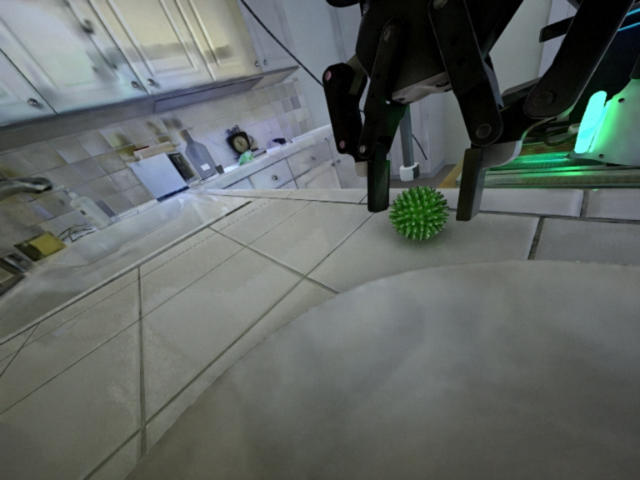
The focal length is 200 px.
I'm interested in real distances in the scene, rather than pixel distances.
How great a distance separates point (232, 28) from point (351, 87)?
1.779m

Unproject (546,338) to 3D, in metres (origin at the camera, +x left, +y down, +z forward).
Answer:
(-0.069, 0.030, 0.060)

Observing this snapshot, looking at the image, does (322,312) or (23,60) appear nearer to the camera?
(322,312)

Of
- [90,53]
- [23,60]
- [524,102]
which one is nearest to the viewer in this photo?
[524,102]

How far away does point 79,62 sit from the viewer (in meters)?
0.909

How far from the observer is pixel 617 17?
61 millimetres

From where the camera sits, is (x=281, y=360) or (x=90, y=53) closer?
(x=281, y=360)

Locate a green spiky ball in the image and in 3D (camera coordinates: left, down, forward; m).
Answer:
(424,213), at (-0.066, -0.017, 0.125)

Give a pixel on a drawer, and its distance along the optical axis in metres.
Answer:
(272,177), 1.333 metres

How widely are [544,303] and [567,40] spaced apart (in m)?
0.090

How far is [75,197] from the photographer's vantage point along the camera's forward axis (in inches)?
31.44

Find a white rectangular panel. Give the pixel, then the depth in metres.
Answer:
[172,169], 1.110 metres

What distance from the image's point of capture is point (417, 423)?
6.1cm

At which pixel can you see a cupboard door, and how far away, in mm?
(222, 41), 1246 mm

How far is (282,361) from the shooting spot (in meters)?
0.074

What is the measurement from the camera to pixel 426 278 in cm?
7.8

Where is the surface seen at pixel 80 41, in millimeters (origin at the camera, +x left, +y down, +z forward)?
(1087, -902, 900)

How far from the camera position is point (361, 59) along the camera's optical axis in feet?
0.405

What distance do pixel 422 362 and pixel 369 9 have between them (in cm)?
17.9

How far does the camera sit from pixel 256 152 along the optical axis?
1.520 meters

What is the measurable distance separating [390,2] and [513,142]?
0.096 metres
